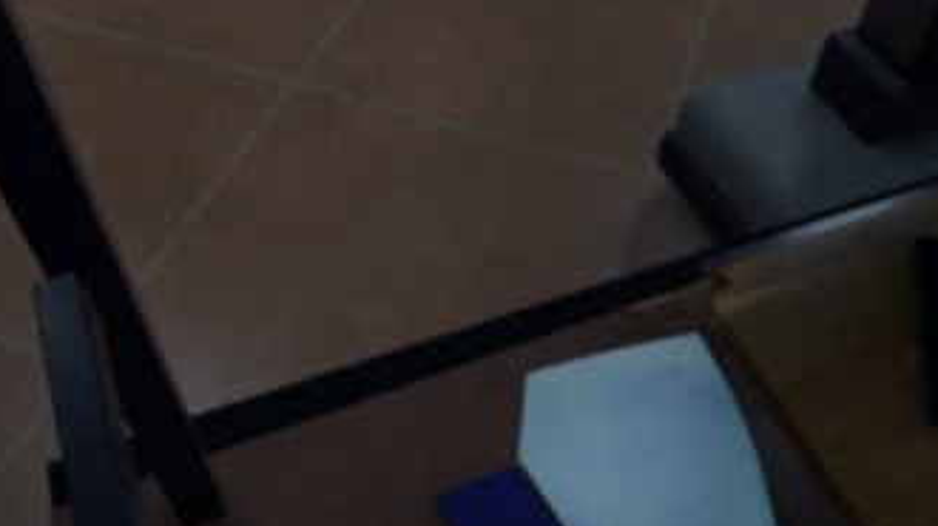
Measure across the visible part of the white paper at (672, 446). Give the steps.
True size ≈ 14.7 cm
Opposite edges: (554, 513), (738, 410)
Size in pixels = sqrt((738 - 554)^2 + (513 - 410)^2) = 211 px
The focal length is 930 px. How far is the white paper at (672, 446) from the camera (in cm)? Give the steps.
Distance from the camera = focal length * true size / size in pixels = 930 * 14.7 / 211 = 64.8 cm
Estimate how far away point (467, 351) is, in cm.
68.3
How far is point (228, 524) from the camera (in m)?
0.598
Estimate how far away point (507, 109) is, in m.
1.486
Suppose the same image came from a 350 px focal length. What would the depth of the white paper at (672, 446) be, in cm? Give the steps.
Distance from the camera = focal length * true size / size in pixels = 350 * 14.7 / 211 = 24.4 cm
